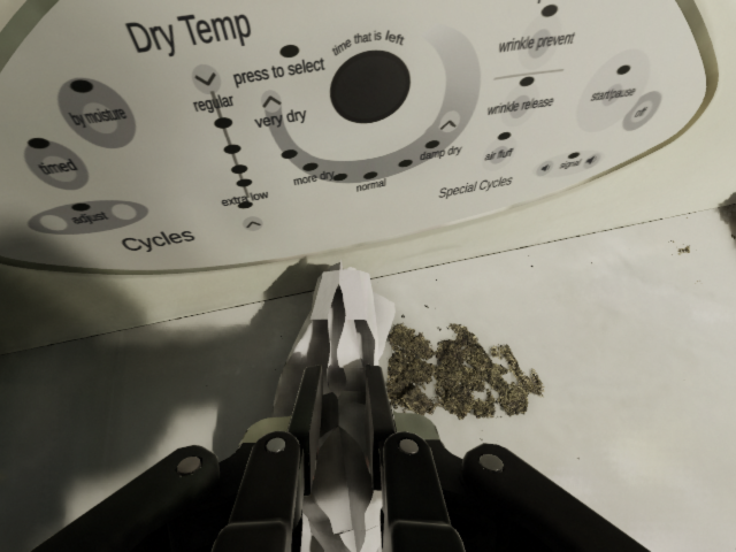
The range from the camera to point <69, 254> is 126mm.
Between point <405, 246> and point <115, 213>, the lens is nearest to point <115, 213>.
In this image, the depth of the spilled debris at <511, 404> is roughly 165mm.
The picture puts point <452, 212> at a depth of 171mm.
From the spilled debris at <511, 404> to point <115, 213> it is 215mm.
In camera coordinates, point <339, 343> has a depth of 120mm.
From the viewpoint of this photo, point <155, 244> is 134mm away.
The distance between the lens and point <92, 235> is 122mm.
